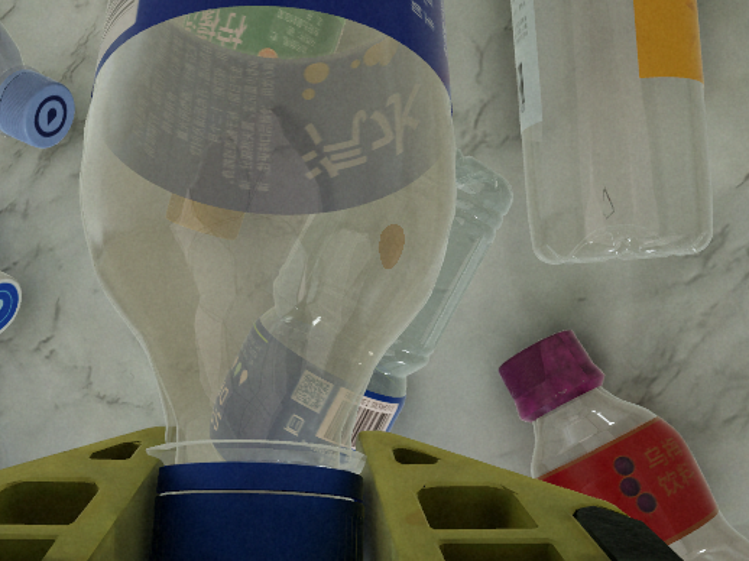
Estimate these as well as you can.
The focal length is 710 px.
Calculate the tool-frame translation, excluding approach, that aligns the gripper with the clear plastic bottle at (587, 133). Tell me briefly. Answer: 9.1 cm to the right and 0.8 cm up.
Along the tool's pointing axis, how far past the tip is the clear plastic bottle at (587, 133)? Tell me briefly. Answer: Approx. 13.3 cm.
